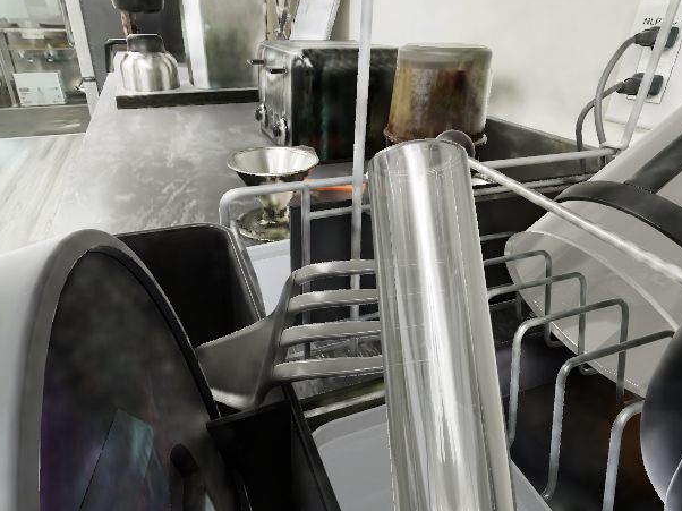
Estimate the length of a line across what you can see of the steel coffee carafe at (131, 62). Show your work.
Actual size ~ 20.8 cm
Endpoints: (105, 62), (176, 62)
Apparent size = 176 - 105 = 71 px
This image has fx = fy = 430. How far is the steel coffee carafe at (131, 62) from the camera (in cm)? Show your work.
Distance = focal length * actual size / apparent size = 430 * 20.8 / 71 = 126.0 cm
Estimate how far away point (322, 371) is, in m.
0.07
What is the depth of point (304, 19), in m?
1.17
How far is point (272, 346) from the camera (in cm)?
8.5
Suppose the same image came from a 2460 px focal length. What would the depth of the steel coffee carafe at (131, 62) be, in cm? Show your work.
Distance = focal length * actual size / apparent size = 2460 * 20.8 / 71 = 720.7 cm
